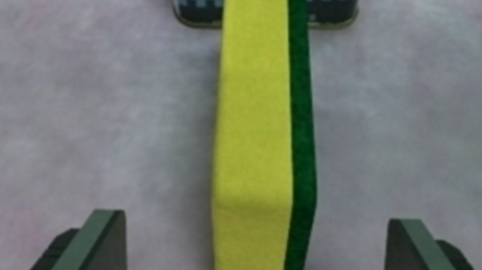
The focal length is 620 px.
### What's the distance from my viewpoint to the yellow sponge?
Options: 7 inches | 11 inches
7 inches

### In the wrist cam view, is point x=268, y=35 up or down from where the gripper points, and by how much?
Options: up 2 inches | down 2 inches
up 2 inches

